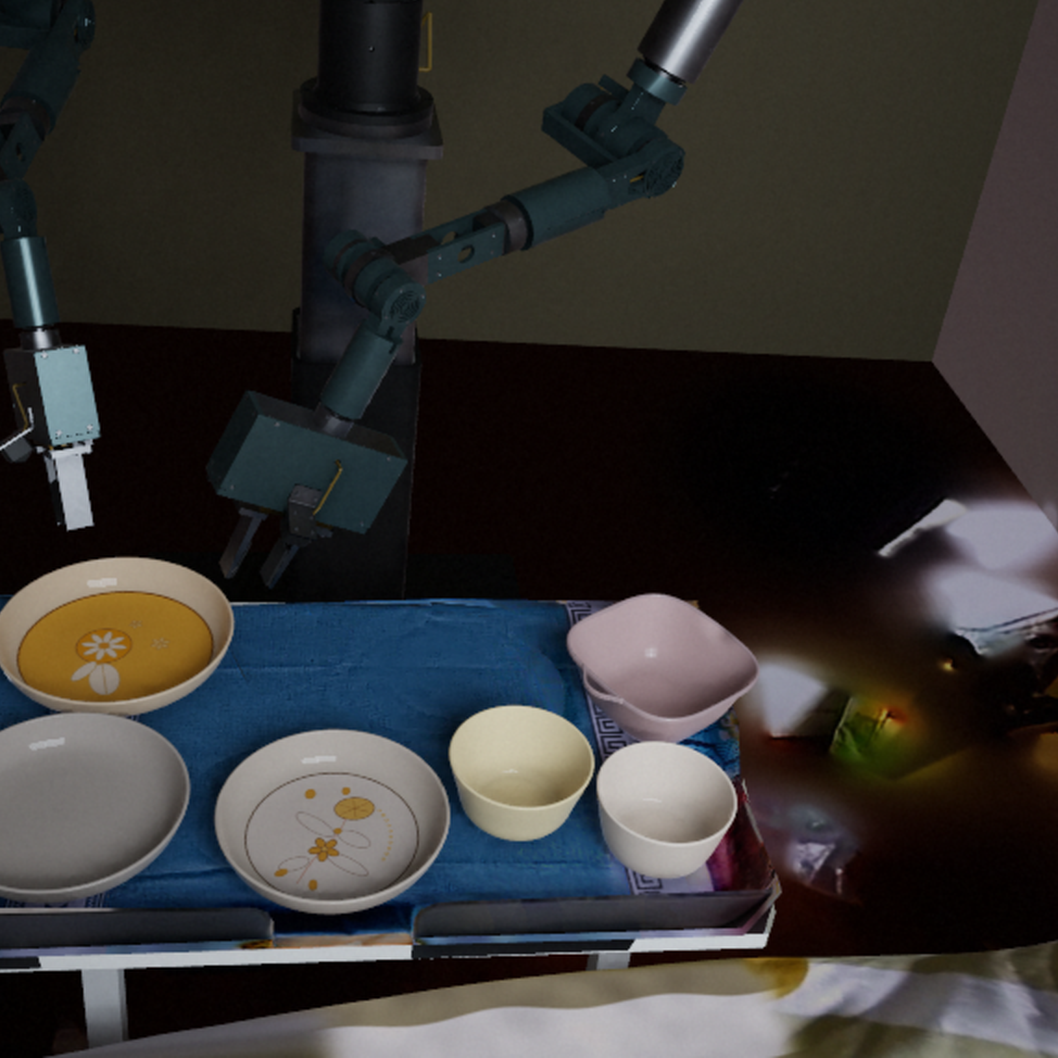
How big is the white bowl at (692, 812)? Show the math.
True size ~ 11.5 cm
Edge pixels: (667, 741), (667, 878)
Apparent size = 878 - 741 = 137 px
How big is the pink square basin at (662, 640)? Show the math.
True size ~ 14.8 cm
Edge pixels: (604, 609), (715, 720)
Apparent size = sqrt((715 - 604)**2 + (720 - 609)**2) = 157 px
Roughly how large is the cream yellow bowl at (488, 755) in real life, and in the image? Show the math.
True size ~ 11.7 cm
Edge pixels: (458, 789), (592, 751)
Apparent size = sqrt((592 - 458)**2 + (789 - 751)**2) = 139 px
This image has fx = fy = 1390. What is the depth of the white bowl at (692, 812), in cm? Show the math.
Distance = focal length * true size / apparent size = 1390 * 11.5 / 137 = 116.7 cm
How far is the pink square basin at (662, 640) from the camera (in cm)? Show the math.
Distance = focal length * true size / apparent size = 1390 * 14.8 / 157 = 131.0 cm
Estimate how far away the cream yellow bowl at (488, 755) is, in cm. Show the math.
Distance = focal length * true size / apparent size = 1390 * 11.7 / 139 = 117.0 cm
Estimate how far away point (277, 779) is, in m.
1.142
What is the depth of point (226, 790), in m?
1.095
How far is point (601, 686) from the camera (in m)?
1.210
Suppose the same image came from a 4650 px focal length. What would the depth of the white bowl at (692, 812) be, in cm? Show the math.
Distance = focal length * true size / apparent size = 4650 * 11.5 / 137 = 390.3 cm
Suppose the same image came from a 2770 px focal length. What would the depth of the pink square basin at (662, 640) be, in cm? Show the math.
Distance = focal length * true size / apparent size = 2770 * 14.8 / 157 = 261.1 cm
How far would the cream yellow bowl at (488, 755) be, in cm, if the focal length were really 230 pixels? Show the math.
Distance = focal length * true size / apparent size = 230 * 11.7 / 139 = 19.4 cm
